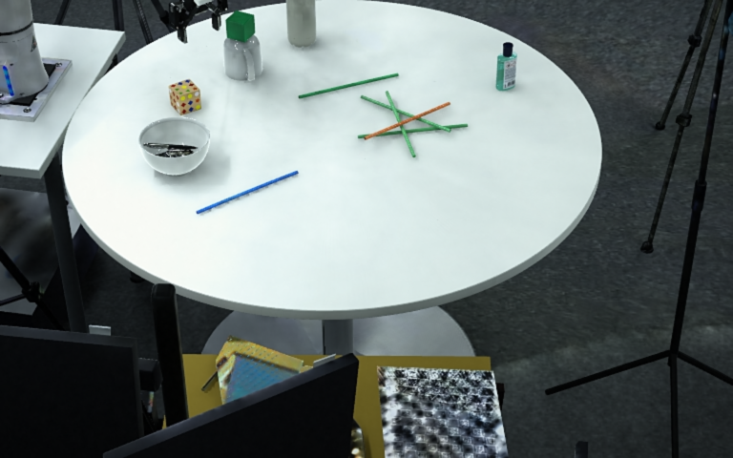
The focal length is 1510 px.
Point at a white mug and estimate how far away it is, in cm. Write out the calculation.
Position in the image: (235, 60)
Endpoints: (240, 42), (244, 80)
Apparent size = √((244 − 240)² + (80 − 42)²) = 38 px
Physical size ≈ 9.3 cm
Distance from the camera = focal length × physical size ÷ apparent size = 1510 × 9.3 ÷ 38 = 369.6 cm
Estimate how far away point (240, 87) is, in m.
3.541
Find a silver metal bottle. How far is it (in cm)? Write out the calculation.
Position in the image: (302, 34)
Endpoints: (287, 23), (315, 23)
Apparent size = 315 − 287 = 28 px
Physical size ≈ 6.8 cm
Distance from the camera = focal length × physical size ÷ apparent size = 1510 × 6.8 ÷ 28 = 366.7 cm
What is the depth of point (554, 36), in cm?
509.1
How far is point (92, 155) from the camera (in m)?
3.332
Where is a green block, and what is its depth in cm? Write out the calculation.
Position in the image: (241, 31)
Endpoints: (225, 22), (254, 30)
Apparent size = √((254 − 225)² + (30 − 22)²) = 30 px
Physical size ≈ 7.4 cm
Distance from the camera = focal length × physical size ÷ apparent size = 1510 × 7.4 ÷ 30 = 372.5 cm
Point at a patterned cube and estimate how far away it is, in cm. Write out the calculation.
Position in the image: (182, 98)
Endpoints: (180, 82), (190, 112)
Apparent size = √((190 − 180)² + (112 − 82)²) = 32 px
Physical size ≈ 7.3 cm
Distance from the camera = focal length × physical size ÷ apparent size = 1510 × 7.3 ÷ 32 = 344.5 cm
